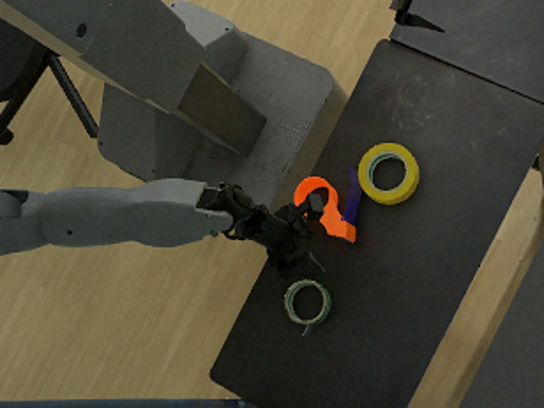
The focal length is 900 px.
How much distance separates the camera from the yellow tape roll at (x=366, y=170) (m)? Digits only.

1.80

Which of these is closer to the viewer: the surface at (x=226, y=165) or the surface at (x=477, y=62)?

surface at (x=477, y=62)

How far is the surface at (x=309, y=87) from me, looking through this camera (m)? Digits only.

2.45

